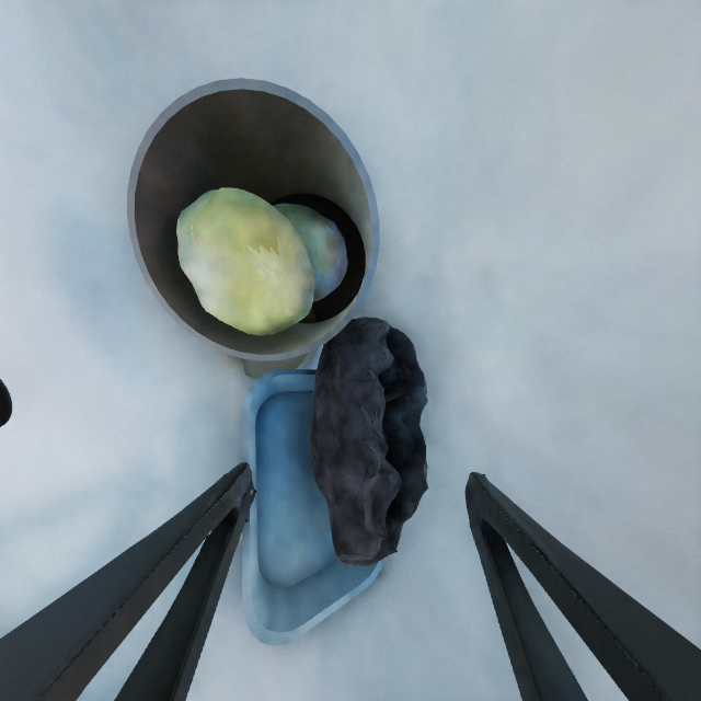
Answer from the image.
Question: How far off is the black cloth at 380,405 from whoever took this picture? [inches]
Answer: Around 3.9 inches.

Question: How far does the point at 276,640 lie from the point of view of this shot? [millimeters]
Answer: Around 91 millimeters.

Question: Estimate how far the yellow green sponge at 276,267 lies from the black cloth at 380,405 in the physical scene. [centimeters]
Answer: Around 6.8 centimeters.

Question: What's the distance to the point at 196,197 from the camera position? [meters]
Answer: Around 0.098 meters.

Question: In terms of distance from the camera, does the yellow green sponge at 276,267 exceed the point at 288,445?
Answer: No.

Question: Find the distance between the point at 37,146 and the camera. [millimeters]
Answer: Around 100 millimeters.

